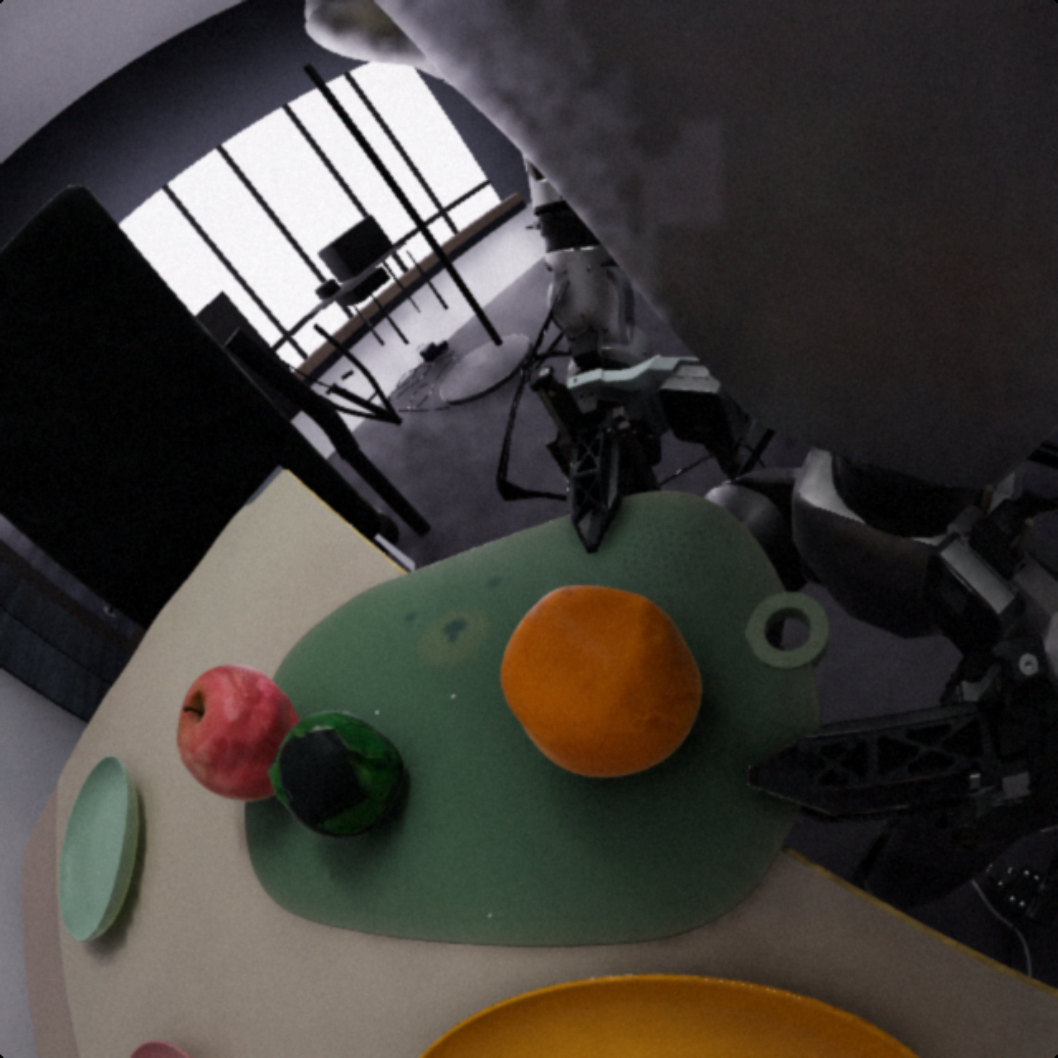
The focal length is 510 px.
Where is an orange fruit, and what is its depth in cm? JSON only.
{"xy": [619, 708], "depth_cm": 13.6}
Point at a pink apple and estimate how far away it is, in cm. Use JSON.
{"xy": [233, 703], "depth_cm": 21.6}
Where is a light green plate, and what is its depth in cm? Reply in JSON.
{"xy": [103, 830], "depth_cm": 30.8}
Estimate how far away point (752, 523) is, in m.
0.312
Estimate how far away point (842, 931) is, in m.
0.103
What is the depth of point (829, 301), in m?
0.108
